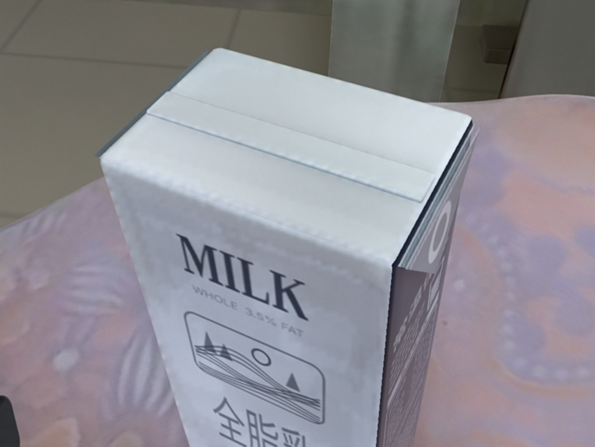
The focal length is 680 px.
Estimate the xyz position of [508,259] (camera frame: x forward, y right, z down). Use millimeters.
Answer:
(280, 87, 15)

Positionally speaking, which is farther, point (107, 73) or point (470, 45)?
point (470, 45)

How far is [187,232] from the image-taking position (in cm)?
11.7

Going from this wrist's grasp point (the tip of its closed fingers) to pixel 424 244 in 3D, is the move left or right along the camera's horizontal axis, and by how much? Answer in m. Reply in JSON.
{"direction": "right", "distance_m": 0.018}

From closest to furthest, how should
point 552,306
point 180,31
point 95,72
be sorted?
point 552,306 → point 95,72 → point 180,31

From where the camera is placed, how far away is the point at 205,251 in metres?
0.118

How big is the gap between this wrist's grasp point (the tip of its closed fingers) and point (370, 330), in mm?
20

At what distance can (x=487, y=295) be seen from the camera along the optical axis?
26.7cm

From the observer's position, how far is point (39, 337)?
25.5cm

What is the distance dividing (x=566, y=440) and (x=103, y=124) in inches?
59.67

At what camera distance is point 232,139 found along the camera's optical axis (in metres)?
0.116

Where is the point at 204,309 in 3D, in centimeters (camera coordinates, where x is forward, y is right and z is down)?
(13.3, -1.8, 1.7)

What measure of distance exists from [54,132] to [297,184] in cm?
158.3

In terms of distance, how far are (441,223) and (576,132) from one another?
25.5 cm

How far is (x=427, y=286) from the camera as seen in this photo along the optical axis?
132 mm

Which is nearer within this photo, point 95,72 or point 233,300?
point 233,300

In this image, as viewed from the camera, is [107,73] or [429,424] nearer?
[429,424]

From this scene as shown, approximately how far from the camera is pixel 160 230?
0.397ft

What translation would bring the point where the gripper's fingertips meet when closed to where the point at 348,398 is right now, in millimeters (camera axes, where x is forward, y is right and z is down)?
(31, 8, 4)

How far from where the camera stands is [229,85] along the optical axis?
0.420ft

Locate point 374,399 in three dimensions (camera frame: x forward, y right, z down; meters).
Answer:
(0.125, 0.014, 0.033)

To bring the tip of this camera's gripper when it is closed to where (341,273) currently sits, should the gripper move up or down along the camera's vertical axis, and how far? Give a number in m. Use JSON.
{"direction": "up", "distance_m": 0.021}

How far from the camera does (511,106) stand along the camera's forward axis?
1.177 feet

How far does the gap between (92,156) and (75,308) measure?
4.327 ft

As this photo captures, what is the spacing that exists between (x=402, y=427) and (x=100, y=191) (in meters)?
0.202

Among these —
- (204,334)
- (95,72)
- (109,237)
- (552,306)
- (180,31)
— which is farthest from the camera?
(180,31)

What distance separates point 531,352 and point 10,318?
0.198 meters
